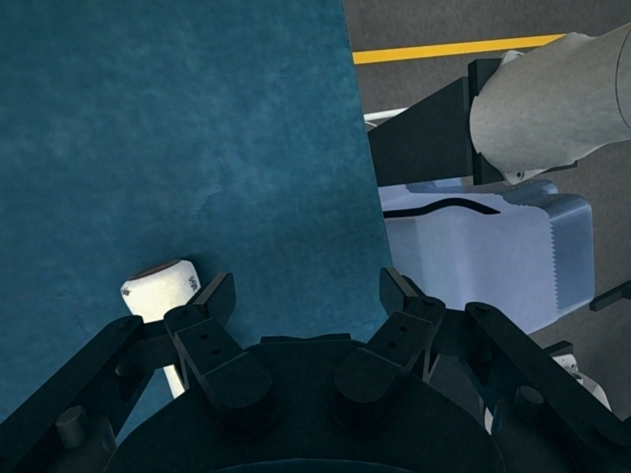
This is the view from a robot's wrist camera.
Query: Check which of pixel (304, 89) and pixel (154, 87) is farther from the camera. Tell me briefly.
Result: Pixel (304, 89), by depth.
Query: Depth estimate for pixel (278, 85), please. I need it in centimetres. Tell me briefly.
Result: Looks like 28.9 cm.
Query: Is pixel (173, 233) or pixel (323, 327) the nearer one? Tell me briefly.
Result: pixel (173, 233)
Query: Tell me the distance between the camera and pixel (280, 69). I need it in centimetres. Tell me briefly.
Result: Approximately 28.8 cm.
